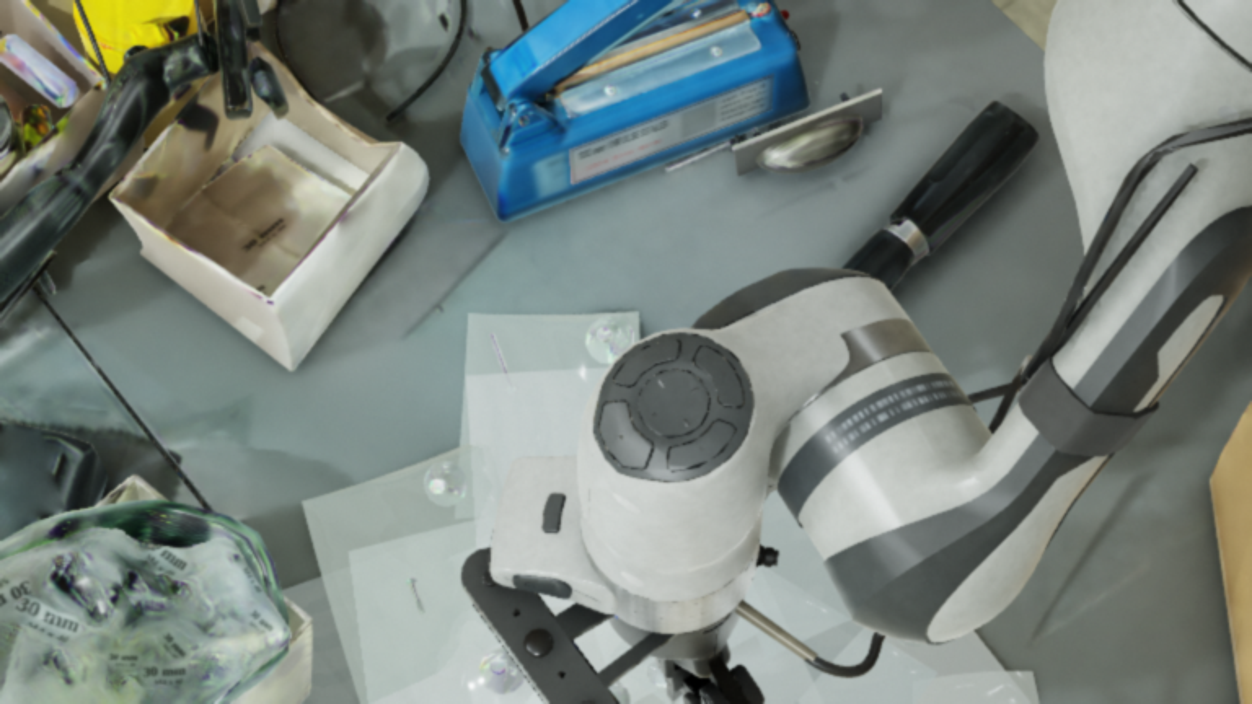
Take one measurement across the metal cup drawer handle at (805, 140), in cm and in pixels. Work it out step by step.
Actual size ≈ 10.5 cm
Endpoints: (735, 168), (881, 111)
Apparent size = √((881 − 735)² + (168 − 111)²) = 157 px
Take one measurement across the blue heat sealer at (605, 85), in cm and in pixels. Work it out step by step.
Actual size ≈ 22.1 cm
Endpoints: (460, 140), (788, 17)
Apparent size = √((788 − 460)² + (140 − 17)²) = 350 px
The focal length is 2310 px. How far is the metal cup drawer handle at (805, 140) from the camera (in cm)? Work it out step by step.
Depth = focal length × actual size ÷ apparent size = 2310 × 10.5 ÷ 157 = 154.5 cm
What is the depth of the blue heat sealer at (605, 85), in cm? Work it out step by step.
Depth = focal length × actual size ÷ apparent size = 2310 × 22.1 ÷ 350 = 145.9 cm
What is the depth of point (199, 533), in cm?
126.5
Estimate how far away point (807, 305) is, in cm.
105.0
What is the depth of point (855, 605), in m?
1.030
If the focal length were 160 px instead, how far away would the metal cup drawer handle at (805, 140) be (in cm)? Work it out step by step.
Depth = focal length × actual size ÷ apparent size = 160 × 10.5 ÷ 157 = 10.7 cm
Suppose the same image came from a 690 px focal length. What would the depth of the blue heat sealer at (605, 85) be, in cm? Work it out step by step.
Depth = focal length × actual size ÷ apparent size = 690 × 22.1 ÷ 350 = 43.6 cm
